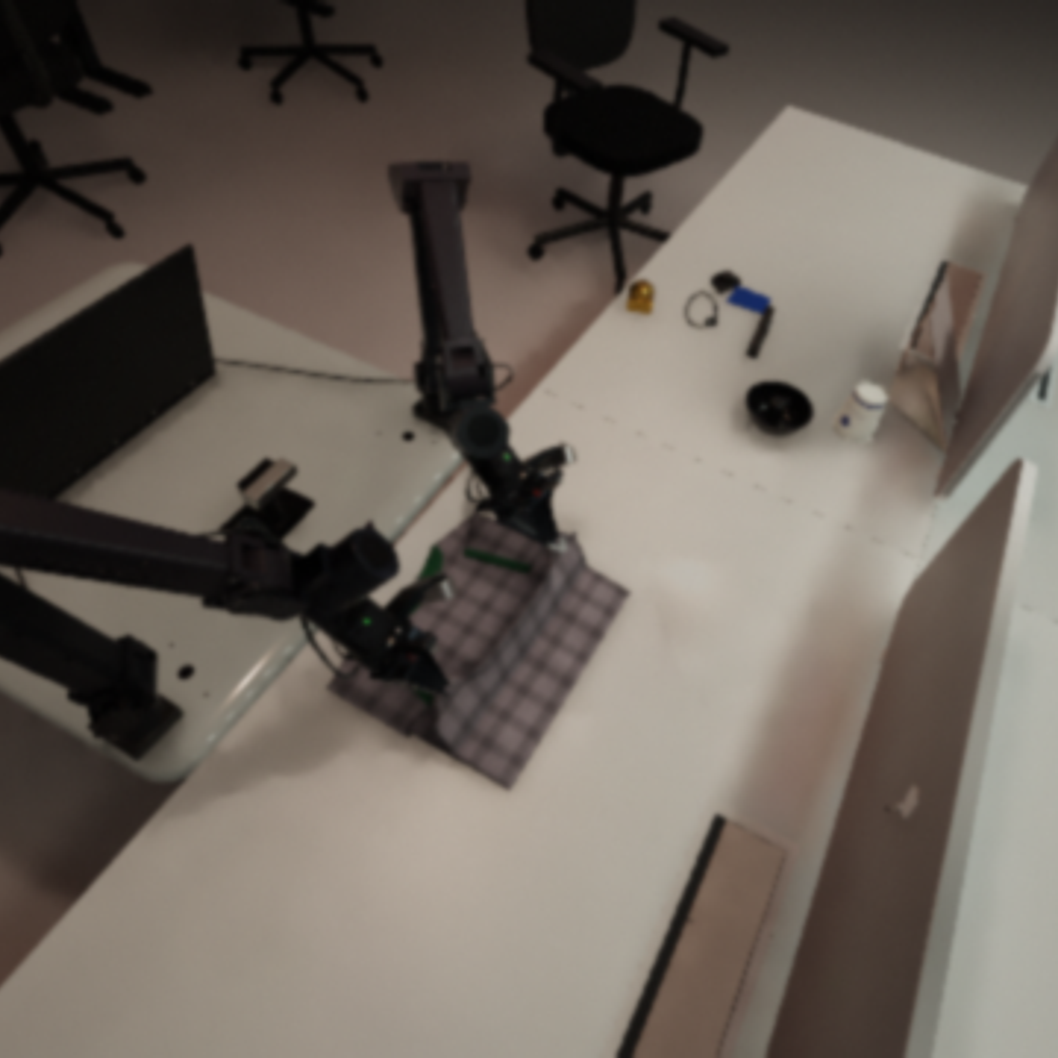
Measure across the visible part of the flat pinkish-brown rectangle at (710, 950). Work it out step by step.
True span ≈ 7.6 cm
Opposite edges: (679, 938), (746, 964)
Span in pixels = √((746 - 679)² + (964 - 938)²) = 72 px
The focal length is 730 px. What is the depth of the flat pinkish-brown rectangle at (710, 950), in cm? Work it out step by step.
Depth = focal length × true span / span in pixels = 730 × 7.6 / 72 = 77.1 cm
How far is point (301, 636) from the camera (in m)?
0.96
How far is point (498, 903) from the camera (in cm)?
79.1
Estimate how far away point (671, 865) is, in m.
0.83
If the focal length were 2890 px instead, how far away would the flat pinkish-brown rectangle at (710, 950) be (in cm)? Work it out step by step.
Depth = focal length × true span / span in pixels = 2890 × 7.6 / 72 = 305.1 cm
